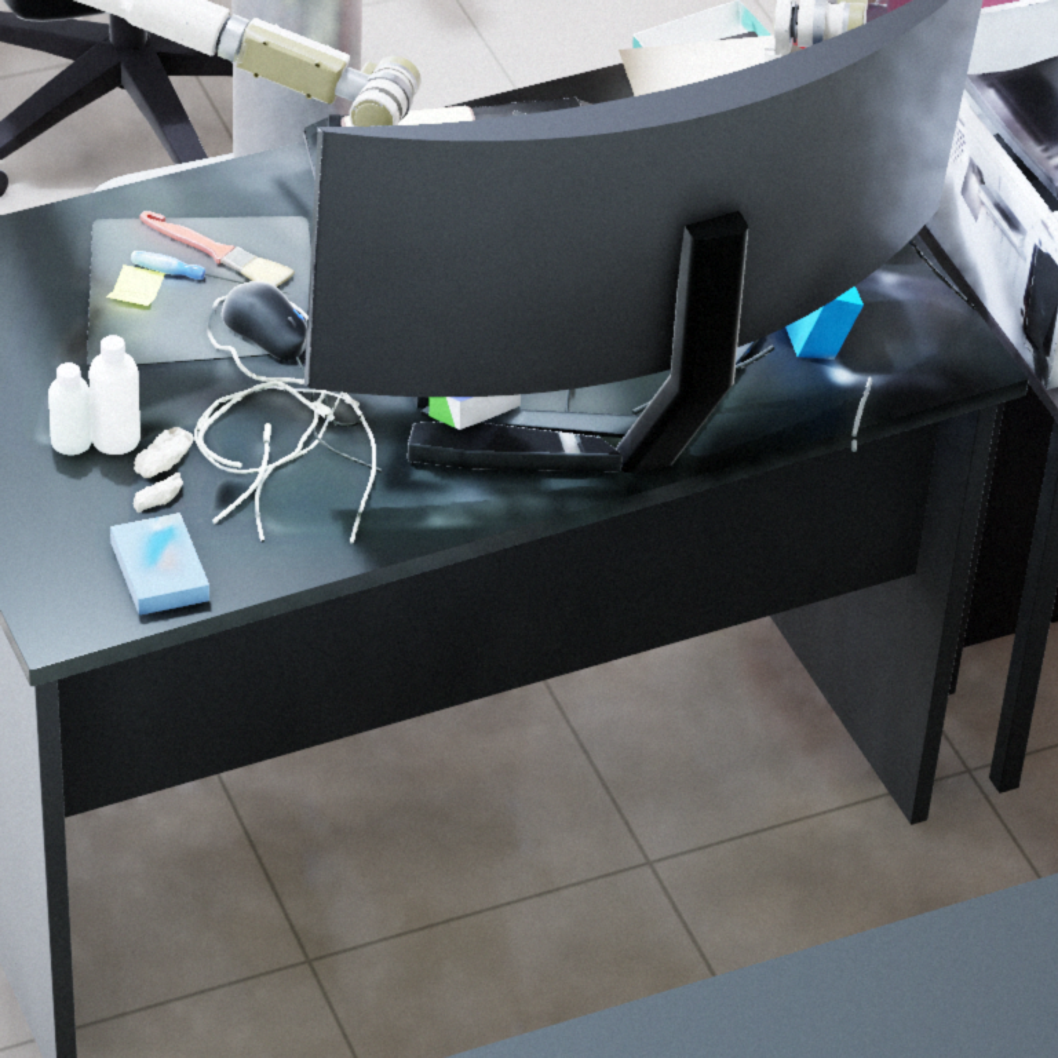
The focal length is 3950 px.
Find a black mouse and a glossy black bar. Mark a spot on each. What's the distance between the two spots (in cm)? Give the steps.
Black mouse: pixel (245, 314), depth ≈ 441.1 cm
Glossy black bar: pixel (544, 453), depth ≈ 429.7 cm
Gap in the image plane ≈ 37.3 cm
Depth gap = 441.1 - 429.7 = 11.4 cm
Straight-line distance = √(gap in the image plane² + depth gap²) = √(37.3² + 11.4²) = 39.0 cm
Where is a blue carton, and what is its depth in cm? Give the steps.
Location: (156, 577)
Edges: (124, 577), (195, 549)
Apparent size = √((195 - 124)² + (577 - 549)²) = 76 px
Real size ≈ 8.0 cm
Distance = focal length · real size / apparent size = 3950 · 8.0 / 76 = 415.8 cm
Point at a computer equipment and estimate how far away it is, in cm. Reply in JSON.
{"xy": [579, 210], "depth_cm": 403.0}
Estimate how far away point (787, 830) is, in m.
4.982
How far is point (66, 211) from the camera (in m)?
4.576
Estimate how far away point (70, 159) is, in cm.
585.2
